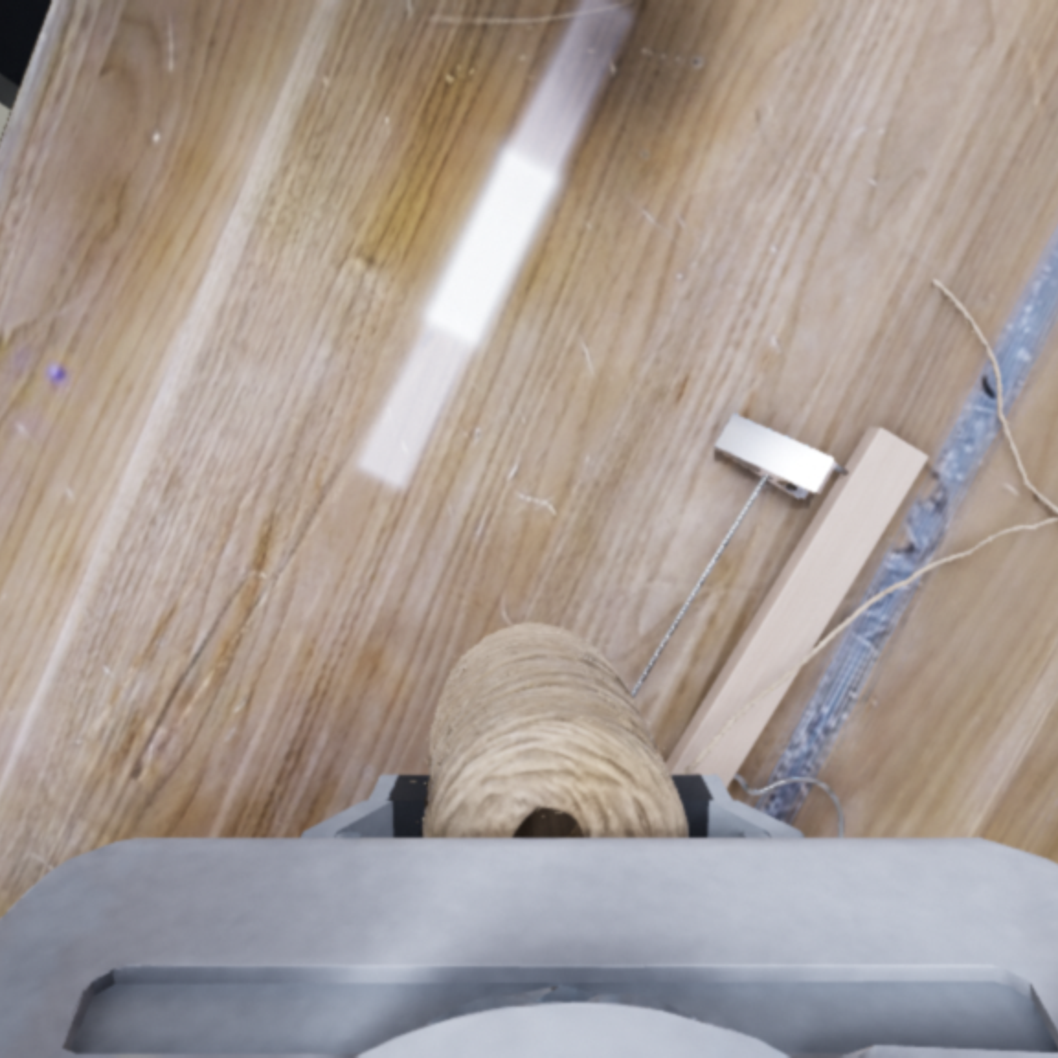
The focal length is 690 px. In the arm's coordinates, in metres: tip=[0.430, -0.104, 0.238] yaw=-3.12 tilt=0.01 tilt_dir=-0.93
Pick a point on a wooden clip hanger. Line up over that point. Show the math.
Wooden clip hanger: at (882, 469)
Going straight down, the gripper lands at: (545, 650)
Offset right in the image: about 0.155 m
Offset up in the image: about 0.090 m
Image right, in the arm's axes = (cos(yaw), sin(yaw)) = (cos(-3.12), sin(-3.12)) = (-1.000, -0.022)
Image up, in the arm's axes = (-sin(yaw), cos(yaw)) = (0.022, -1.000)
Move = offset right * image right + offset up * image up = 0.155 * (-1.000, -0.022) + 0.090 * (0.022, -1.000) = (-0.153, -0.093) m
New position = tip + move = (0.430, -0.104) + (-0.153, -0.093) = (0.277, -0.197) m
Distance to move = sqrt((-0.153)^2 + (-0.093)^2) = 0.179 m
Lined up before moving (within 0.02 m)? 0.179 >= 0.02, so no
